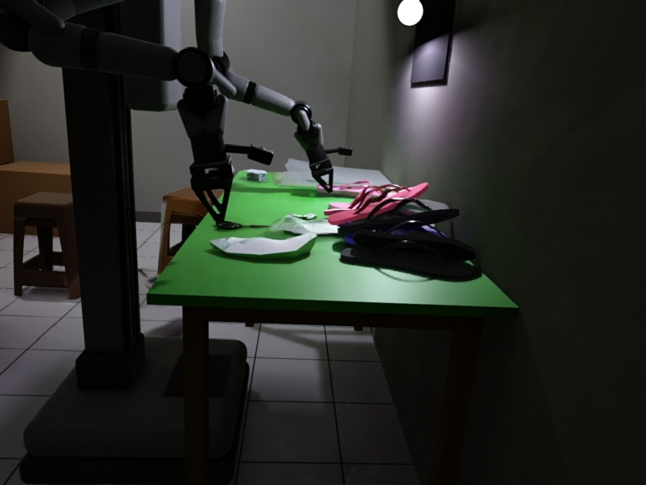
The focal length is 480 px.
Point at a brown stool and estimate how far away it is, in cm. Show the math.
Position in the image: (51, 207)
Endpoints: (45, 192), (47, 286)
Apparent size = √((47 − 45)² + (286 − 192)²) = 94 px
Physical size ≈ 43.9 cm
Depth = focal length × physical size / apparent size = 480 × 43.9 / 94 = 224.2 cm
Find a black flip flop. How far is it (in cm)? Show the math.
Position in the image: (451, 247)
Endpoints: (361, 229), (469, 245)
Apparent size = √((469 − 361)² + (245 − 229)²) = 109 px
Physical size ≈ 20.6 cm
Depth = focal length × physical size / apparent size = 480 × 20.6 / 109 = 90.7 cm
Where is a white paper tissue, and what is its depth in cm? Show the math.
Position in the image: (303, 244)
Endpoints: (221, 250), (314, 244)
Apparent size = √((314 − 221)² + (250 − 244)²) = 93 px
Physical size ≈ 17.9 cm
Depth = focal length × physical size / apparent size = 480 × 17.9 / 93 = 92.4 cm
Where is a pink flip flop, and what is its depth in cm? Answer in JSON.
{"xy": [346, 190], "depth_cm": 152.3}
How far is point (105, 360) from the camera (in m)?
1.212
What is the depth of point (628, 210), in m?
0.527
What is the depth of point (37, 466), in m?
1.098
